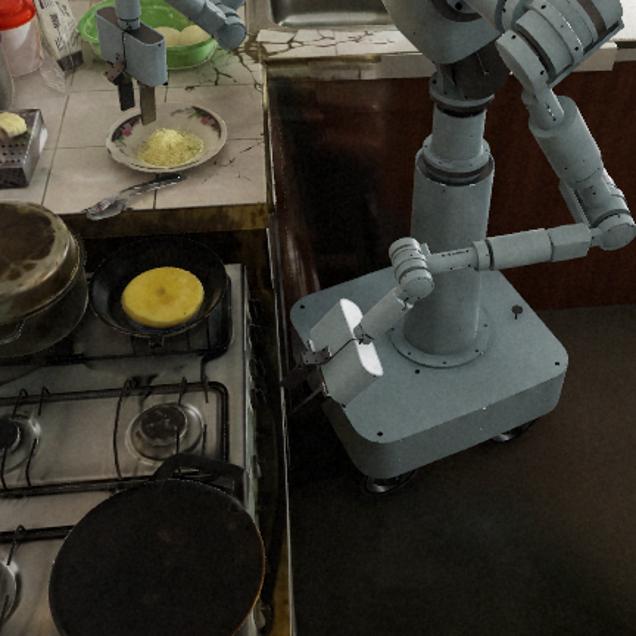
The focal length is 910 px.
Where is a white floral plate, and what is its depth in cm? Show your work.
Position in the image: (192, 119)
Opposite edges: (106, 136), (226, 136)
Size in pixels = 226 - 106 = 120 px
True size ~ 22.9 cm
Distance = focal length * true size / size in pixels = 910 * 22.9 / 120 = 173.7 cm
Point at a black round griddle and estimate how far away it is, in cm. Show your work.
Position in the image: (181, 536)
Opposite edges: (62, 543), (263, 543)
Size in pixels = 263 - 62 = 201 px
True size ~ 27.4 cm
Distance = focal length * true size / size in pixels = 910 * 27.4 / 201 = 124.0 cm
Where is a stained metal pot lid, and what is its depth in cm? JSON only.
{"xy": [9, 258], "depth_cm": 140.2}
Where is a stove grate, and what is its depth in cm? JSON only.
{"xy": [53, 486], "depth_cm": 134.0}
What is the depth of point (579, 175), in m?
1.376
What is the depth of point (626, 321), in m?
2.717
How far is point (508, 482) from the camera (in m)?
2.315
